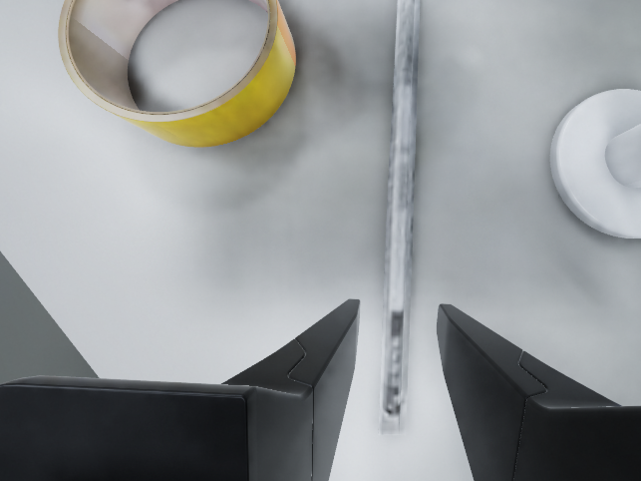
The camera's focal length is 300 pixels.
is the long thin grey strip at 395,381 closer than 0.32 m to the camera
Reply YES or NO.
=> YES
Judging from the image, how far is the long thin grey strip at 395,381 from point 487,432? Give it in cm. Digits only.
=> 7.1
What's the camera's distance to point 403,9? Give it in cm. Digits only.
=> 13.1
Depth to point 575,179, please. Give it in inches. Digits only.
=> 4.4
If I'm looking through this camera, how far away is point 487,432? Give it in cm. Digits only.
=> 6.2
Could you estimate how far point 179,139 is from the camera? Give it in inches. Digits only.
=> 5.8
